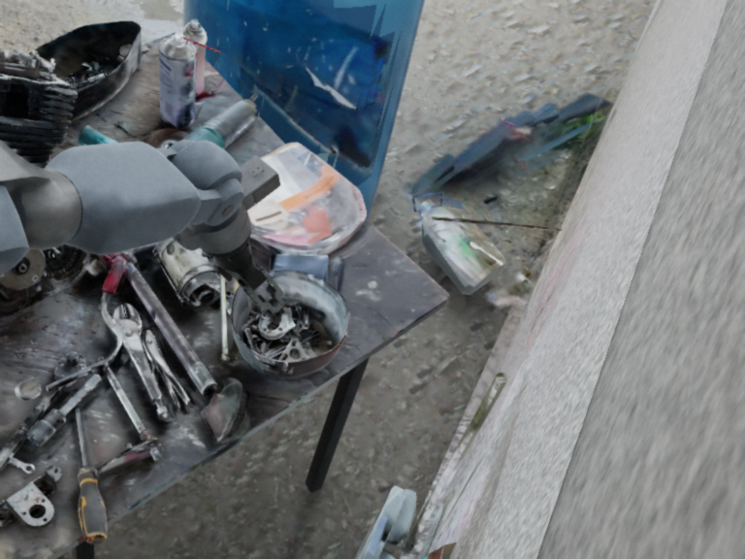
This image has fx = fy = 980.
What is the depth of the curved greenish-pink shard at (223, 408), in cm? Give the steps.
Actual size ≈ 8.5 cm
Endpoints: (209, 430), (241, 383)
Size in pixels = √((241 − 209)² + (430 − 383)²) = 57 px
Depth = focal length × actual size ÷ size in pixels = 980 × 8.5 ÷ 57 = 146.1 cm
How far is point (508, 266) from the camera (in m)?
2.81
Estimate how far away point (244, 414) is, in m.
1.48
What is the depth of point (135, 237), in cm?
98.4
